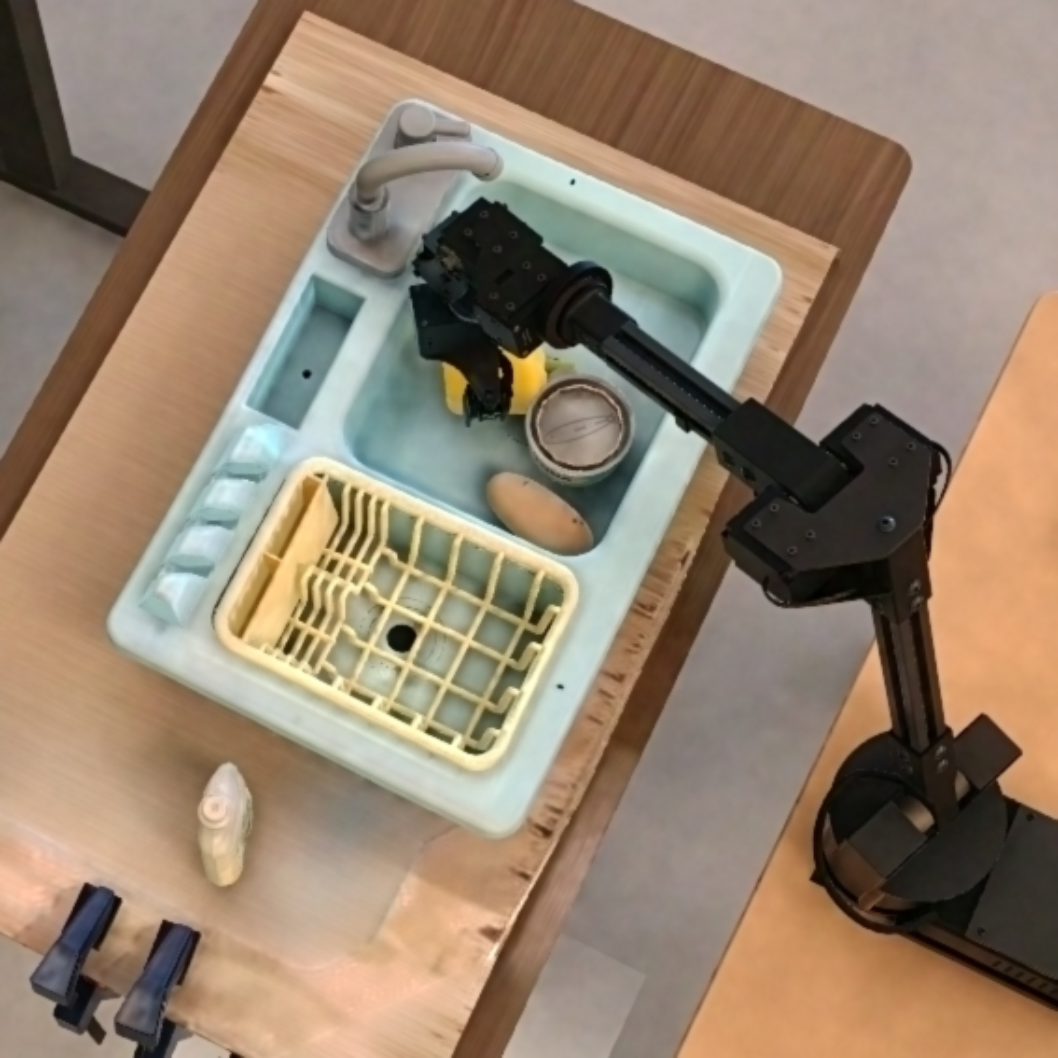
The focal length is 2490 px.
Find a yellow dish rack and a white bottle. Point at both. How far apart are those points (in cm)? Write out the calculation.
Yellow dish rack: pixel (303, 525), depth ≈ 144.2 cm
White bottle: pixel (234, 797), depth ≈ 140.0 cm
Offset in the image plane ≈ 15.8 cm
Depth offset = 144.2 - 140.0 = 4.2 cm
Straight-line distance = √(offset in the image plane² + depth offset²) = √(15.8² + 4.2²) = 16.3 cm
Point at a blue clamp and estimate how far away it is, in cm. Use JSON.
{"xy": [137, 1027], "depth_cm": 139.4}
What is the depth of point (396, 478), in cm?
151.1
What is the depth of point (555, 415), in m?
1.500
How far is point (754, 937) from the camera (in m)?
1.467
